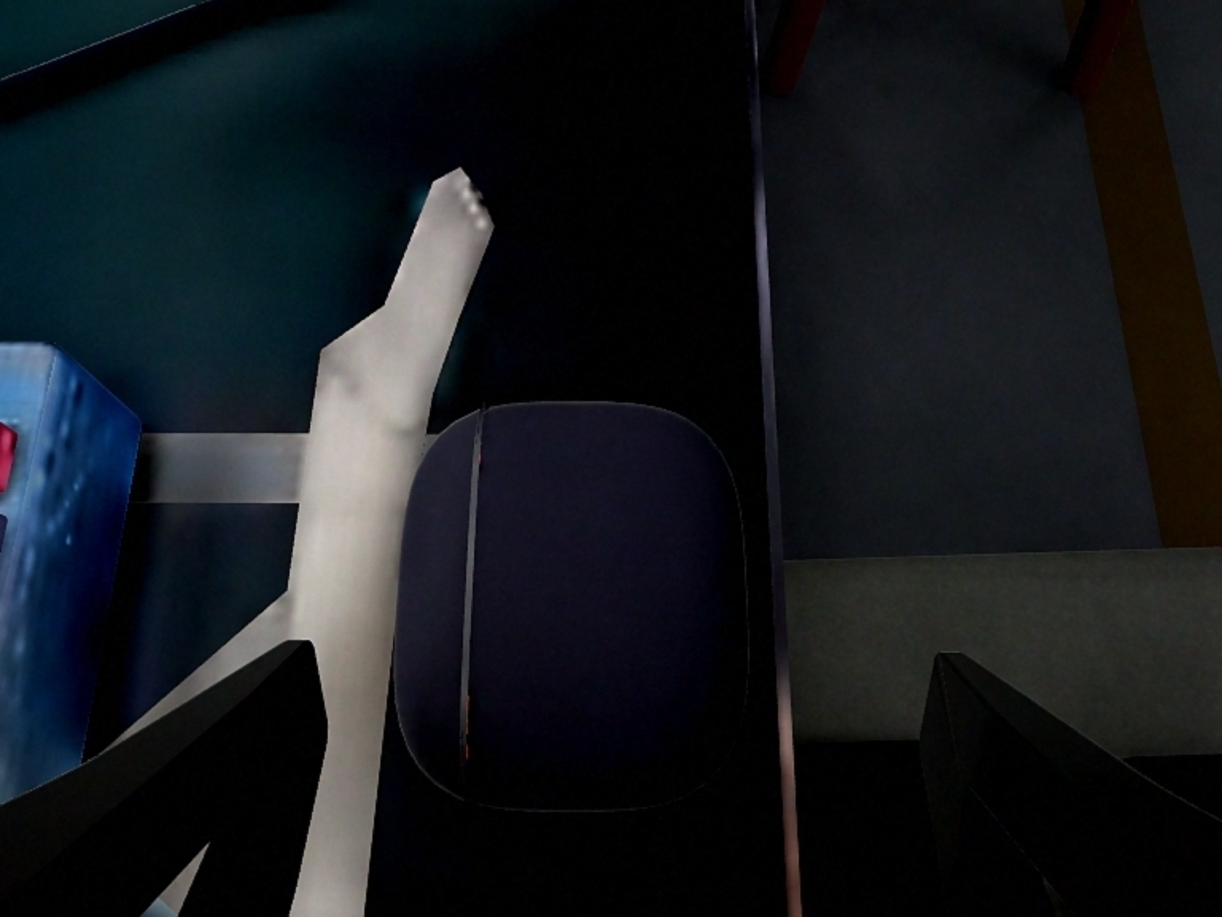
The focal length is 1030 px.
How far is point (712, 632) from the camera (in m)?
0.13
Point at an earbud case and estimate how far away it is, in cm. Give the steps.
Position in the image: (579, 548)
Opposite edges: (571, 401), (571, 811)
Apparent size = 811 - 401 = 410 px
True size ≈ 5.5 cm
Distance = focal length · true size / apparent size = 1030 · 5.5 / 410 = 13.8 cm
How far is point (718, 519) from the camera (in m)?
0.14
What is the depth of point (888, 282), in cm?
104.4
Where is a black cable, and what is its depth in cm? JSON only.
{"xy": [83, 69], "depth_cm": 19.0}
